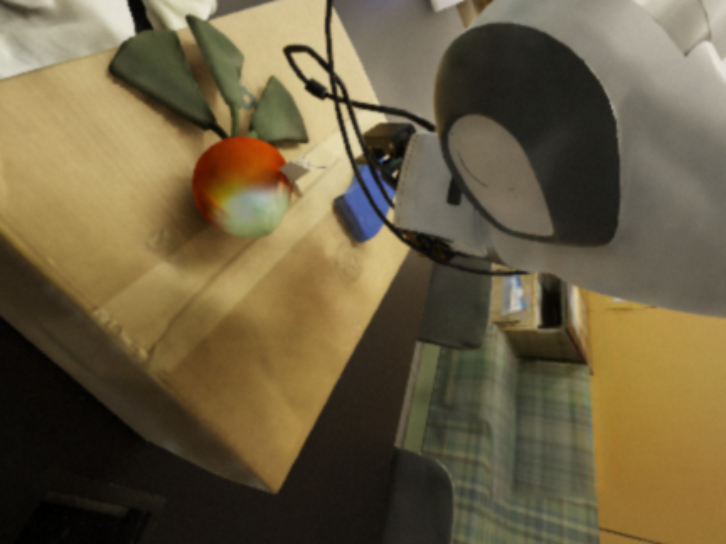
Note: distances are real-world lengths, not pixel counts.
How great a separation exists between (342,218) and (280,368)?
7.52 inches

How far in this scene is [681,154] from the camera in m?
0.134

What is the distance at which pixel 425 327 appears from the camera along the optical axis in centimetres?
134.4

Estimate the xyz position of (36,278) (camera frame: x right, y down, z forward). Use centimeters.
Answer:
(-20.5, 0.3, 22.8)

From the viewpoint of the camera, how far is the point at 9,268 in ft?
0.787

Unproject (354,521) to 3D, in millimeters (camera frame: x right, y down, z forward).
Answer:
(-21, 514, 811)

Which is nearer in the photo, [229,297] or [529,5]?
[529,5]

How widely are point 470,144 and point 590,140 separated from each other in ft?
0.152

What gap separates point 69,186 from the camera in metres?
0.231

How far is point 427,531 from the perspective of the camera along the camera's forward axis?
2.915 feet

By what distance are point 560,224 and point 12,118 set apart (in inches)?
11.96

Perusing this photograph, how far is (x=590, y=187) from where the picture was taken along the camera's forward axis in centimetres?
14.6

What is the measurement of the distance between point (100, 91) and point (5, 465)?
15.77 inches

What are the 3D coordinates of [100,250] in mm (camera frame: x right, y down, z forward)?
(-173, -15, 241)

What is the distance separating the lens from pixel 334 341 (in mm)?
415

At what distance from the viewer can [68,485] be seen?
1.400 ft

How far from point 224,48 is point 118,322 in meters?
0.239

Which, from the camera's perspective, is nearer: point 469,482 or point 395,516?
point 395,516

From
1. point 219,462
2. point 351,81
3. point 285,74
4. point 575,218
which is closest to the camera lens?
point 575,218

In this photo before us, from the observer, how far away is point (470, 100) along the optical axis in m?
0.147

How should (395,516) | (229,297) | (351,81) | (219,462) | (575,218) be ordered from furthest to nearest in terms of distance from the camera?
(395,516), (351,81), (219,462), (229,297), (575,218)

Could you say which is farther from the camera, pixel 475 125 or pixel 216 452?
pixel 216 452

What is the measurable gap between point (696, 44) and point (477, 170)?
0.083 metres
